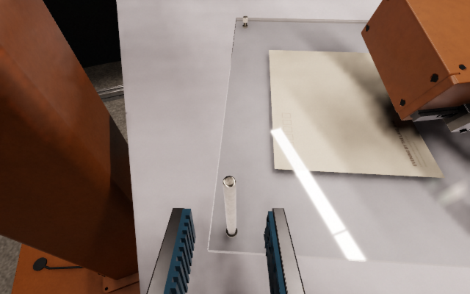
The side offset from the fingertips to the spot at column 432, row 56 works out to 123 millimetres right.
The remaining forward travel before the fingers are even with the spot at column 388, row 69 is 101 millimetres.
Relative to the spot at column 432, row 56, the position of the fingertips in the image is lower.
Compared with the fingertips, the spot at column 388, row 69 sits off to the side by 119 millimetres right.
